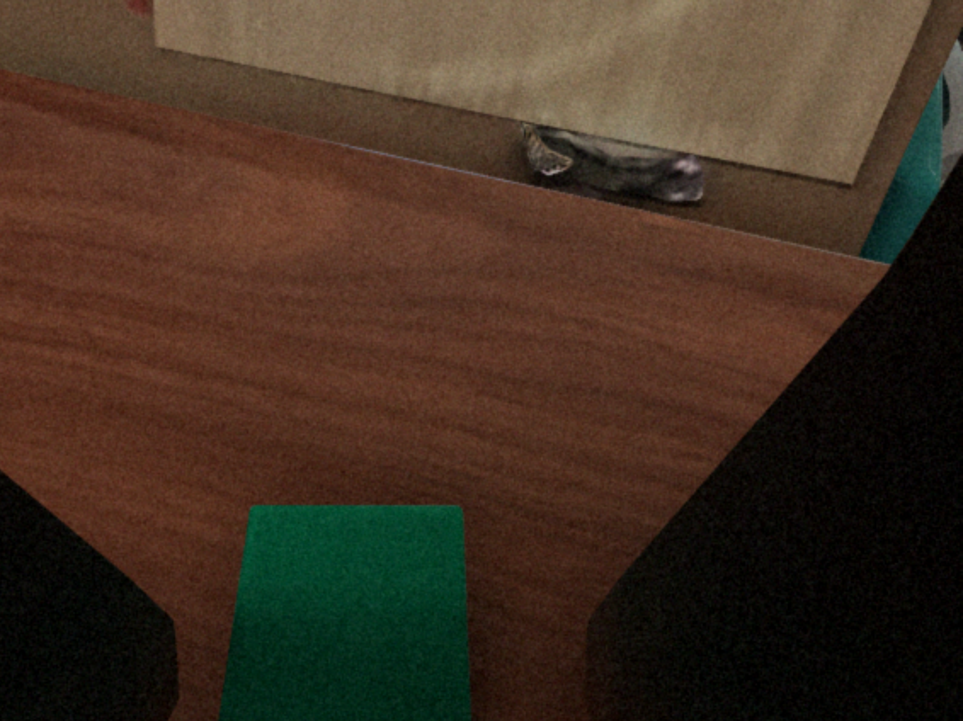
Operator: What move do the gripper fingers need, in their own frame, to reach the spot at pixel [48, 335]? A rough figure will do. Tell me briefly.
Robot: The spot at pixel [48, 335] is 7 cm to the left, 4 cm up and 7 cm forward.
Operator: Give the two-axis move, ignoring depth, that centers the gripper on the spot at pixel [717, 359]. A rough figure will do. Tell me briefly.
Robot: Adjust 7 cm to the right and 3 cm up.
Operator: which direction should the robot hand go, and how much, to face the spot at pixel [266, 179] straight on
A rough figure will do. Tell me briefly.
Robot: You'd go 3 cm to the left and 7 cm up.
